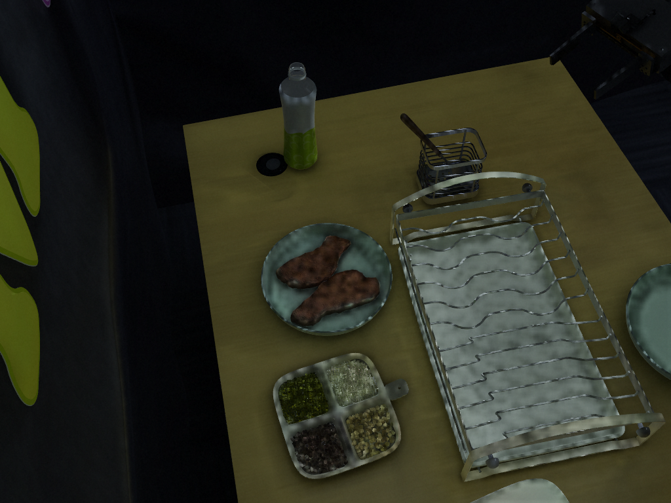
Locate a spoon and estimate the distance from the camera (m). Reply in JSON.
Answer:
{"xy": [407, 118], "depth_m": 1.102}

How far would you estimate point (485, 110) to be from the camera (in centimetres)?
131.3

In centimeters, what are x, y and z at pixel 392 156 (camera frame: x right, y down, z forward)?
(10.6, -17.9, 124.8)

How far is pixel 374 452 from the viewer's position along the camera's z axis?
906 millimetres

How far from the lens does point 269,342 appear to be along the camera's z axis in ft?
3.37

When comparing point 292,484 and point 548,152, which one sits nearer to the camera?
point 292,484

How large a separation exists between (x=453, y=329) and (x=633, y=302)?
0.917ft

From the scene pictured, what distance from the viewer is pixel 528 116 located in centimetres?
129.9

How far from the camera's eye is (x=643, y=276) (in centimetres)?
102.2

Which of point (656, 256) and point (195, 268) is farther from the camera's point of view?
point (195, 268)

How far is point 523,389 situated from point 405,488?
0.740ft

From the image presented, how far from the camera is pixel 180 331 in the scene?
1892 millimetres

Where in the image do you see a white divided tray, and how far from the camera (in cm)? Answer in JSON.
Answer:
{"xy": [349, 409], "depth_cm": 94.1}

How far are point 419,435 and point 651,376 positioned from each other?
1.172 feet

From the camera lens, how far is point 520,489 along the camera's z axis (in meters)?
0.73

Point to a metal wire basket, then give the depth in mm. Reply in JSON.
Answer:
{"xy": [423, 181], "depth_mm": 1197}

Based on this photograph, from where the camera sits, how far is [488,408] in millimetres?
950

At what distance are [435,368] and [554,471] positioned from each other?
0.686ft

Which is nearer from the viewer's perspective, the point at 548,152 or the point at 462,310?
the point at 462,310

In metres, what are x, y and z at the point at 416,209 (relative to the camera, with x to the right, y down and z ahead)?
(0.142, -0.074, 1.173)

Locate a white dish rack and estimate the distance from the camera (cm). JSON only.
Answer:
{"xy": [504, 444], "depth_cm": 80.9}
